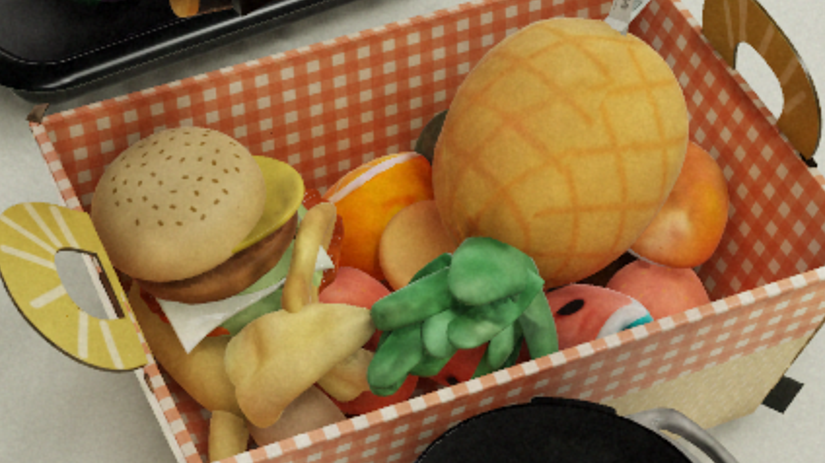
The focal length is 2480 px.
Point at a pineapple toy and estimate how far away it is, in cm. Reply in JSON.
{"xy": [526, 117], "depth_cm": 88.3}
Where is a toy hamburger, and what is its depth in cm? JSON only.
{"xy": [170, 230], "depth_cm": 89.3}
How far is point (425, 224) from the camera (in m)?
0.943
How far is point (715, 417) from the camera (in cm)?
95.2
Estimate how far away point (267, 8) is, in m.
1.068
